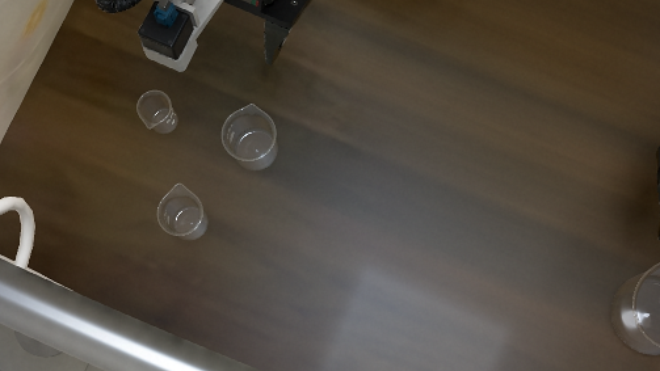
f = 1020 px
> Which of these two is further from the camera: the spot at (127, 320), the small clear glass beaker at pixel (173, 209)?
small clear glass beaker at pixel (173, 209)
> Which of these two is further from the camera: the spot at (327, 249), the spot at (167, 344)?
spot at (327, 249)
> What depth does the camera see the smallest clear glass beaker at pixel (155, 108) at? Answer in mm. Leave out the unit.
1166
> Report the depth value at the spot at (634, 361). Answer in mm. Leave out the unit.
1098
